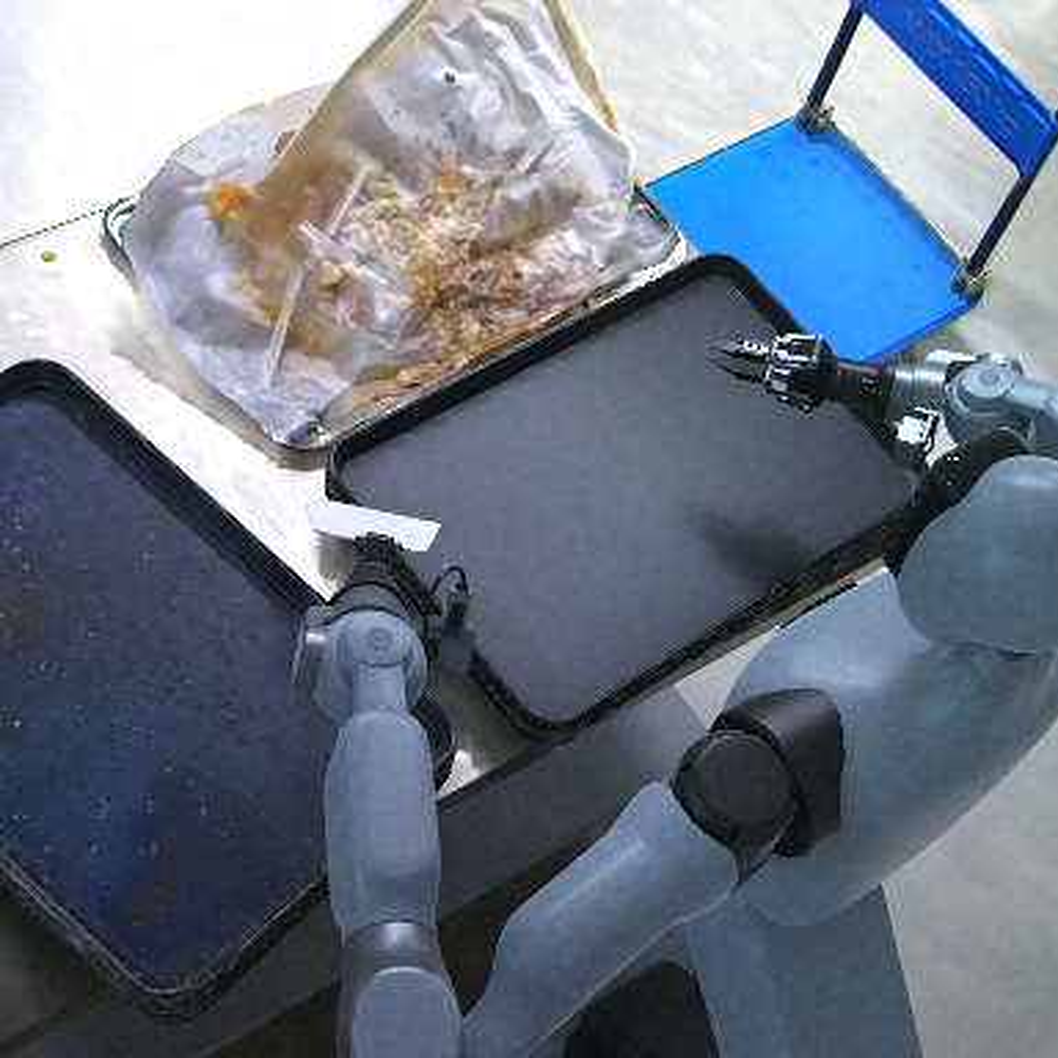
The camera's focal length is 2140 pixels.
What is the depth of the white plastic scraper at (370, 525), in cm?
204.0
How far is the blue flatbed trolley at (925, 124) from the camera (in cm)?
364.5
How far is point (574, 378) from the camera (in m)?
2.407
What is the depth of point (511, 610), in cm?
222.1
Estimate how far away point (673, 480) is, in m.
2.367
